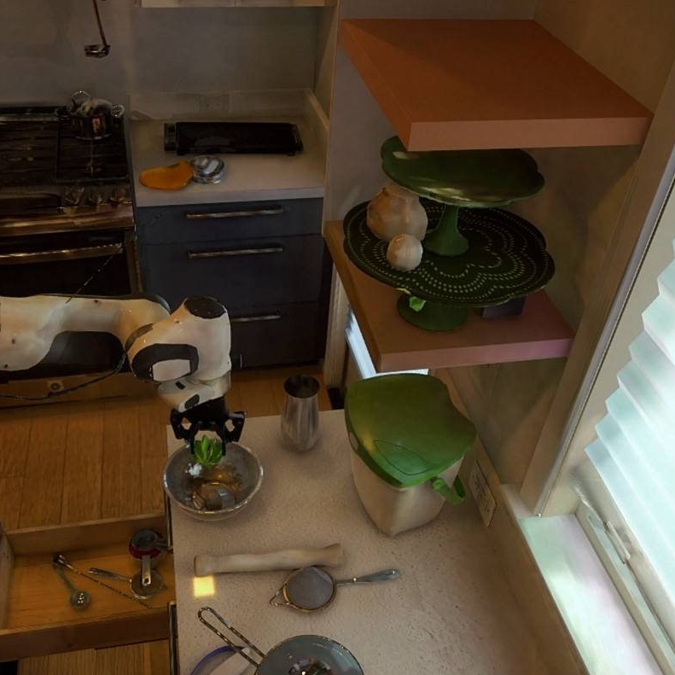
1. Is the green tiered cake stand at (x=514, y=268) less than 60 centimetres from the camera?
no
2. Work out which of the rolling pin at (x=209, y=566) and point (x=78, y=475) is closer to the camera.
the rolling pin at (x=209, y=566)
3. What's the range from the camera to point (x=235, y=95)? (in cm) Round it. Write numbers in words.
three hundred two centimetres
